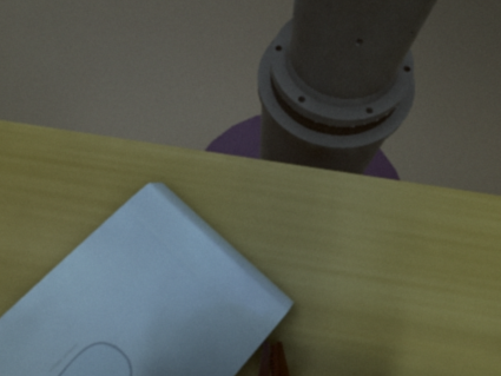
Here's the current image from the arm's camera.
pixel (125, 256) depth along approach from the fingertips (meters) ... 0.01
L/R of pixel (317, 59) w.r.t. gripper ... right
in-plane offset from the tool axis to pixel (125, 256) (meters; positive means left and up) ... +0.11, +0.07
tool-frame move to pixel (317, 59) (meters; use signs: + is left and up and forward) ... -0.04, +0.22, +0.03
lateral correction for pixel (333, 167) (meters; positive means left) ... -0.07
